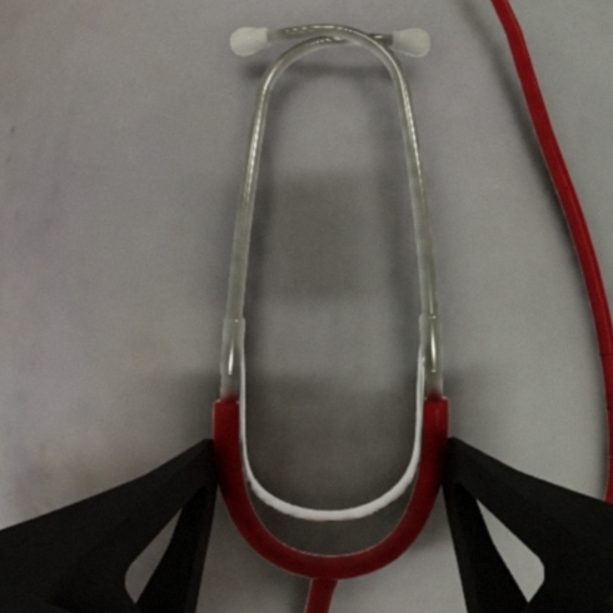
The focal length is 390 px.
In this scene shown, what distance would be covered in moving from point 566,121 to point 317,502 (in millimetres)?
204

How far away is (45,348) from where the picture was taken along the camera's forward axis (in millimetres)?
141

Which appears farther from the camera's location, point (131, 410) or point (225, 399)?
point (131, 410)

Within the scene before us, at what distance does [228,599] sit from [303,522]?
5.4 centimetres

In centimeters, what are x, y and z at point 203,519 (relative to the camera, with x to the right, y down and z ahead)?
(-2.9, 5.9, 9.5)

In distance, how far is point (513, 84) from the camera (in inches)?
5.77

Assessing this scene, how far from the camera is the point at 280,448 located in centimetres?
13.8

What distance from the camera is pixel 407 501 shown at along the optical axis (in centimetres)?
13.6

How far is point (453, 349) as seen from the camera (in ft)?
0.458

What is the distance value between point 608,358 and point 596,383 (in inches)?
0.54

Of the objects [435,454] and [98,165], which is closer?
[435,454]

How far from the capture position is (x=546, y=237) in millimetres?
142

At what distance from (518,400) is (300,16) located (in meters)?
0.196

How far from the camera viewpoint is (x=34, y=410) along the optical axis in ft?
0.458

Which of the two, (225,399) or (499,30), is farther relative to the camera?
(499,30)

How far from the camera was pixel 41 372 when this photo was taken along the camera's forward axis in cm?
14.1

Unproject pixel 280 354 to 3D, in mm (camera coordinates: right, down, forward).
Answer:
(-9, 17, 140)
